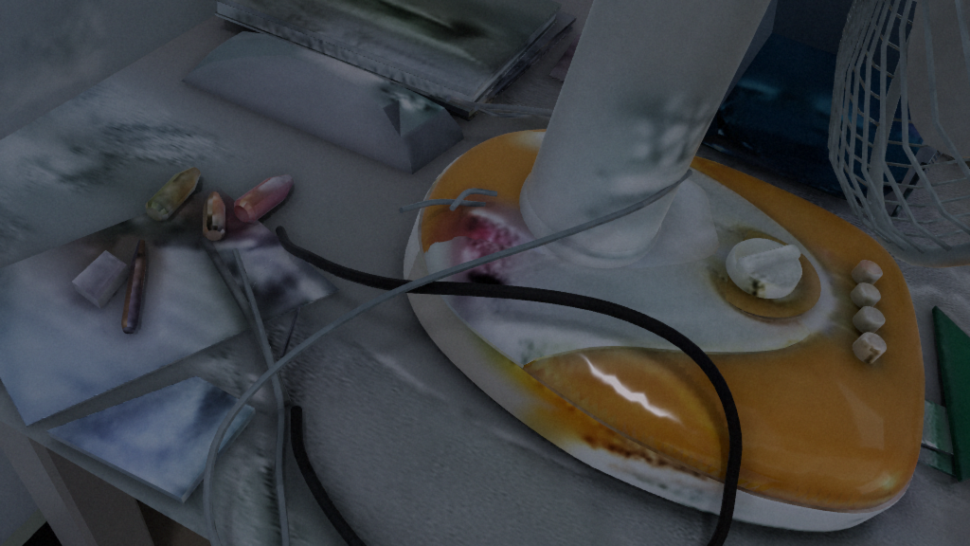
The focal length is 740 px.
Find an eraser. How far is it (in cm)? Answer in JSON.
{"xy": [100, 287], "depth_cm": 36.6}
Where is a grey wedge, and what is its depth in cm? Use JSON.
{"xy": [399, 120], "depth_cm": 48.3}
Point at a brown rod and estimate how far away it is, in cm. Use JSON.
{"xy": [136, 263], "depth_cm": 38.3}
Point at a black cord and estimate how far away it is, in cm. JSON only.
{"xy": [639, 317], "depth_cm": 30.7}
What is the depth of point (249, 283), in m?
0.393
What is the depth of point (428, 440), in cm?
35.4
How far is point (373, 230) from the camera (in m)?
0.442
